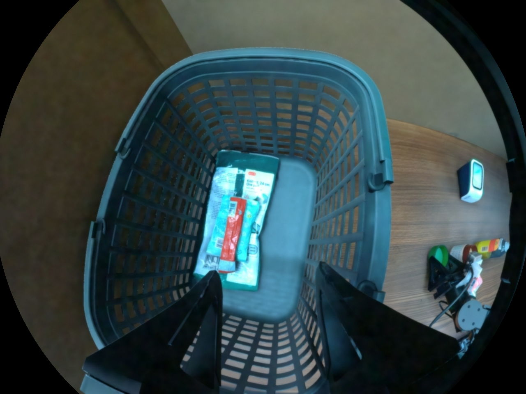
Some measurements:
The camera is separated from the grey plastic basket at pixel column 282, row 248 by 0.366 meters.
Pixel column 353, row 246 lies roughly 0.351 meters from the fingertips.
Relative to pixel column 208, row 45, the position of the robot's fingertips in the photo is lower.
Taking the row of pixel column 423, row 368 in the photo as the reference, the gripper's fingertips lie above it.
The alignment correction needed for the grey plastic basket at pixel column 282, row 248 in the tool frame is 0.044 meters right and 0.158 meters down.
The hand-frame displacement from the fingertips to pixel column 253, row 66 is 0.010 meters left, 0.163 meters up and 0.185 meters forward.
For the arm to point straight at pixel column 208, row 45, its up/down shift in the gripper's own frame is 0.275 meters up.
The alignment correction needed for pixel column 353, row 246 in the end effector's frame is 0.208 meters right and 0.167 meters down.
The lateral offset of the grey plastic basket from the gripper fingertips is 0.044 meters right.
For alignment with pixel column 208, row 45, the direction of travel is left.
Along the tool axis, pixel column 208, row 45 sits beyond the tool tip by 0.332 meters.
